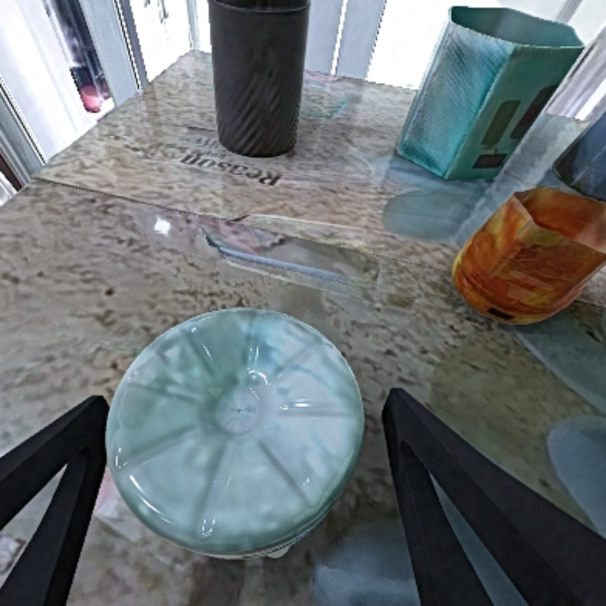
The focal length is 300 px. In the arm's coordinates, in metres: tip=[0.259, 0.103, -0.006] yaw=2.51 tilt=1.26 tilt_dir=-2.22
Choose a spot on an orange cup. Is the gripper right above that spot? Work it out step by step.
Orange cup: at (540, 240)
Going straight down, the gripper lands at: (247, 444)
Offset right in the image ≈ 0.143 m
Offset up in the image ≈ 0.090 m
Image right, in the arm's axes = (cos(yaw), sin(yaw)) = (cos(2.51), sin(2.51)) = (-0.807, 0.590)
Image up, in the arm's axes = (-sin(yaw), cos(yaw)) = (-0.590, -0.807)
Move = offset right × image right + offset up × image up = 0.143 × (-0.807, 0.590) + 0.090 × (-0.590, -0.807) = (-0.169, 0.012) m
New position = tip + move = (0.259, 0.103) + (-0.169, 0.012) = (0.090, 0.115) m
Length of the move = √((-0.169)² + 0.012²) = 0.169 m
Lined up (within 0.02 m)? 0.169 ≥ 0.02, so no
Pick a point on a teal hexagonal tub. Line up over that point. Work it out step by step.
Teal hexagonal tub: at (447, 118)
Going straight down, the gripper lands at: (247, 444)
Offset right in the image ≈ 0.157 m
Offset up in the image ≈ 0.258 m
Image right, in the arm's axes = (cos(yaw), sin(yaw)) = (cos(2.51), sin(2.51)) = (-0.807, 0.590)
Image up, in the arm's axes = (-sin(yaw), cos(yaw)) = (-0.590, -0.807)
Move = offset right × image right + offset up × image up = 0.157 × (-0.807, 0.590) + 0.258 × (-0.590, -0.807) = (-0.279, -0.116) m
New position = tip + move = (0.259, 0.103) + (-0.279, -0.116) = (-0.020, -0.013) m
Length of the move = √((-0.279)² + (-0.116)²) = 0.302 m
Already lined up (within 0.02 m)? 0.302 ≥ 0.02, so no
